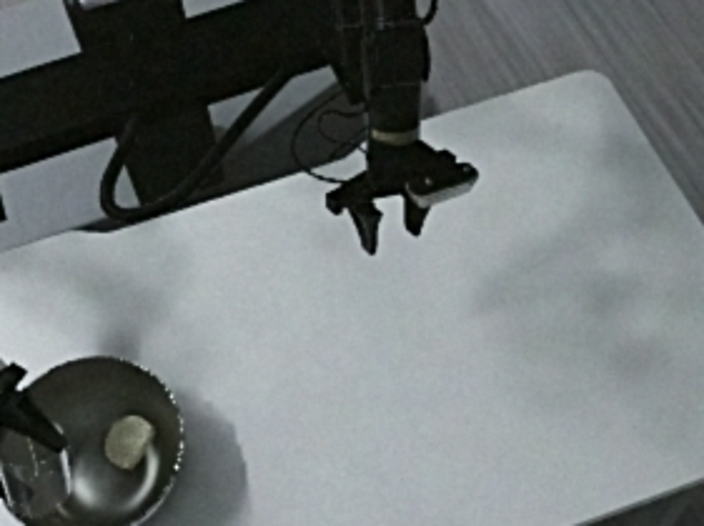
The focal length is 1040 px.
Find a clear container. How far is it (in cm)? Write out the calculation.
Position in the image: (28, 469)
Edge pixels: (22, 515), (40, 445)
Span in pixels = √((40 - 22)² + (515 - 445)²) = 72 px
True span ≈ 7.1 cm
Depth = focal length · true span / span in pixels = 1040 · 7.1 / 72 = 102.6 cm
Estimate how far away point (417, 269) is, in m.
1.37
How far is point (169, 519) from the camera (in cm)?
121.7
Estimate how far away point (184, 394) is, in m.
1.30
